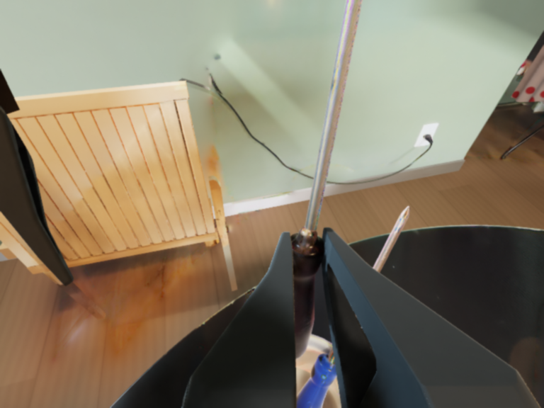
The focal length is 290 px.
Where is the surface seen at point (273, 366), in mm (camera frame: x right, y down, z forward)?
(0, 31, 54)

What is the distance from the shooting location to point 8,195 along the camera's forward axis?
0.113 m

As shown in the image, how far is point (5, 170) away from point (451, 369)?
0.153 meters

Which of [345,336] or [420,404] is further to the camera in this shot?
[345,336]

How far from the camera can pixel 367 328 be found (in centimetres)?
7.0

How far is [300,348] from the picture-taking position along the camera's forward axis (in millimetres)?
144

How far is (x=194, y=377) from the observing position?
0.172ft

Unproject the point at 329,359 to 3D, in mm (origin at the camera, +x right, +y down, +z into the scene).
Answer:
(33, 91, 169)

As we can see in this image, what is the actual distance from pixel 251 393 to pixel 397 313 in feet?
0.119

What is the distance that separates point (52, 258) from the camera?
12.5cm

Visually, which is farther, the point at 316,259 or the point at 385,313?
the point at 316,259

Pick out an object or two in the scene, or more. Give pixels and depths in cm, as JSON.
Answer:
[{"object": "screwdriver", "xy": [311, 259], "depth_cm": 11.4}]

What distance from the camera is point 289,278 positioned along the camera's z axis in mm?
85

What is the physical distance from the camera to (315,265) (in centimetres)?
11.7

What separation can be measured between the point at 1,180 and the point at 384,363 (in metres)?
0.144

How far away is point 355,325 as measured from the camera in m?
0.102

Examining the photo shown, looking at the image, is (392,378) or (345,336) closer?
(392,378)
